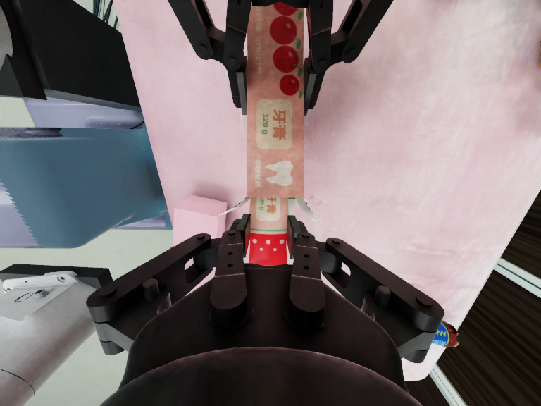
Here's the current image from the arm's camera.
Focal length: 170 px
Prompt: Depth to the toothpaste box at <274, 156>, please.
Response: ~136 millimeters

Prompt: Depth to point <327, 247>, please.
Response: ~107 millimeters

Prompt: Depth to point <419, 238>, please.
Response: ~361 millimeters

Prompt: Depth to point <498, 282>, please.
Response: ~625 millimeters

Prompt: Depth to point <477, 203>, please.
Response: ~331 millimeters

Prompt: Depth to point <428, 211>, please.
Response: ~337 millimeters

